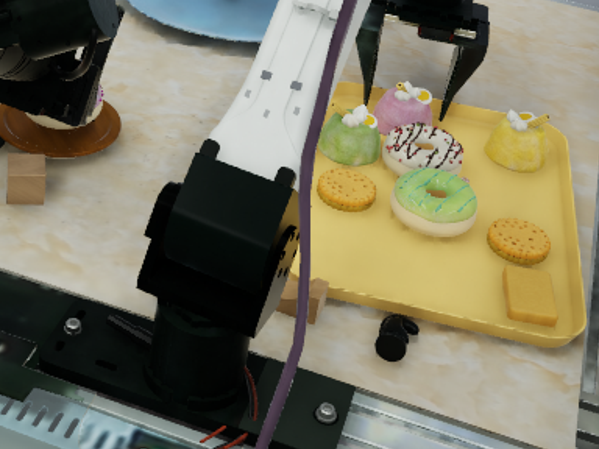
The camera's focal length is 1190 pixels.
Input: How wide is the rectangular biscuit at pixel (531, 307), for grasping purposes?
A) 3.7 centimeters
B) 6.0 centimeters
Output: A
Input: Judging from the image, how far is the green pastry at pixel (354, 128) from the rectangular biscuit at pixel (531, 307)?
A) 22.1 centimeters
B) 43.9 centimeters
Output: A
